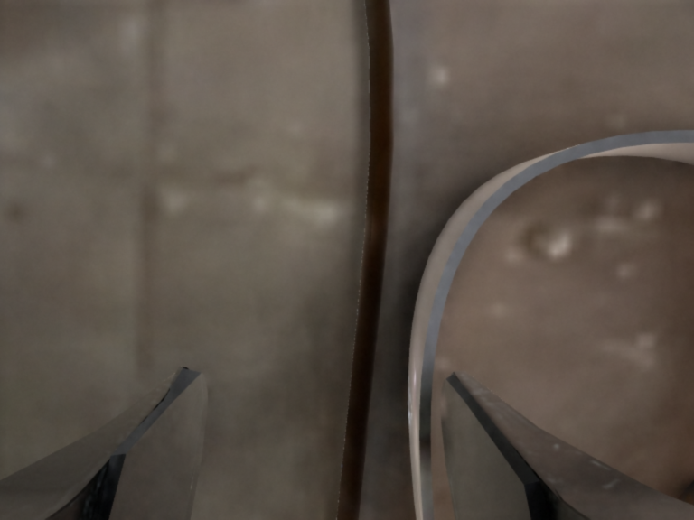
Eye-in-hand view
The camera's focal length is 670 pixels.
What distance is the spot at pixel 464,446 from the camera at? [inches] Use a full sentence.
The distance from the camera to the spot at pixel 464,446 is 4.8 in.
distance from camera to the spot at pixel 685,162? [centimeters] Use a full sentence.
The distance from the camera to the spot at pixel 685,162 is 17.1 cm.
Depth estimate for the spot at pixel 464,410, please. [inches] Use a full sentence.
The distance between the lens and the spot at pixel 464,410 is 4.8 in.
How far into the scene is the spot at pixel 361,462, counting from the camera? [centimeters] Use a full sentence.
The distance between the lens and the spot at pixel 361,462 is 18.4 cm.
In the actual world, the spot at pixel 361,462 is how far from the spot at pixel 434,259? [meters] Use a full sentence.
Between the spot at pixel 361,462 and the spot at pixel 434,259, the distance is 0.061 m.
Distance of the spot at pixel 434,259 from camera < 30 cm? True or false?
true
